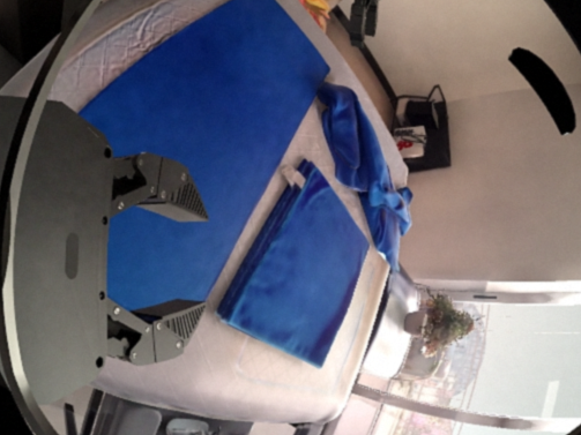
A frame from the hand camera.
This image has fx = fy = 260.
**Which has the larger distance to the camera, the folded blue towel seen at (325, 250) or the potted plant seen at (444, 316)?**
The potted plant.

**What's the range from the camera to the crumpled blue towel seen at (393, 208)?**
0.676 metres.

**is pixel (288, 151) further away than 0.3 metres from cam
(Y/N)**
Y.

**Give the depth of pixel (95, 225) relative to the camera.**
0.065 metres.

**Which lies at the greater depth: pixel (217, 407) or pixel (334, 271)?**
Pixel (334, 271).

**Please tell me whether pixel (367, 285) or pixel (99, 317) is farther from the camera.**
Pixel (367, 285).

